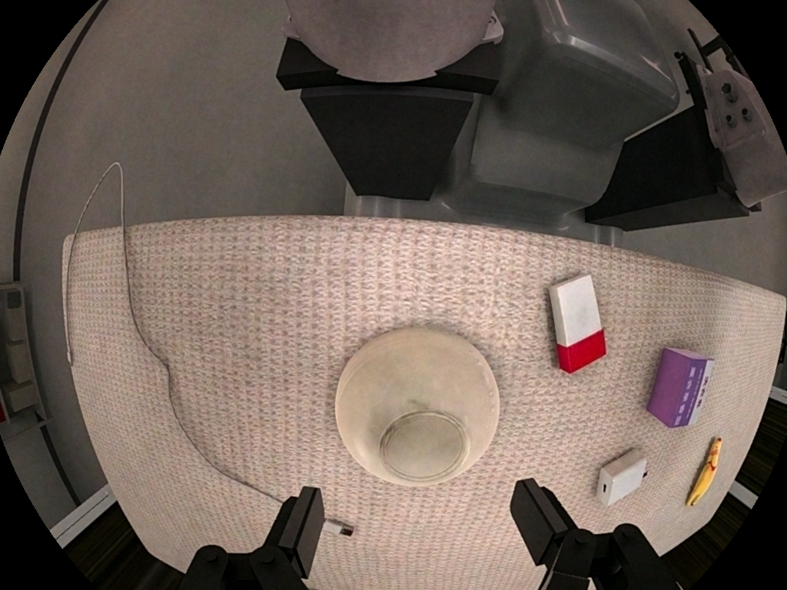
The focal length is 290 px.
Operator: Looking down from my wrist, is point 434,74 off to my left? Yes or no?
Robot: No
Operator: How far in front of the end effector tip, along its axis, is the white charger?
Robot: Still 74 mm.
Operator: Along the approach direction, how far is point 509,67 past the fingertips?
Robot: Still 154 mm.
